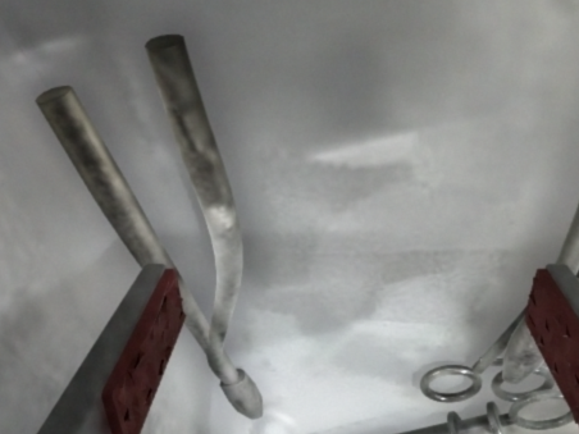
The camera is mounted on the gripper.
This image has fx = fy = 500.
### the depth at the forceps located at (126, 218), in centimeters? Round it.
about 14 cm

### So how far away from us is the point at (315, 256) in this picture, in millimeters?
about 157 mm

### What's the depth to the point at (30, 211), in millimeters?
about 119 mm

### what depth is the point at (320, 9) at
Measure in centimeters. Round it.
about 11 cm

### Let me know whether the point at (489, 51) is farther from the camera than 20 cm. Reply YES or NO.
NO

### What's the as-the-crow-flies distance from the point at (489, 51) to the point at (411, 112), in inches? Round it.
about 1 in

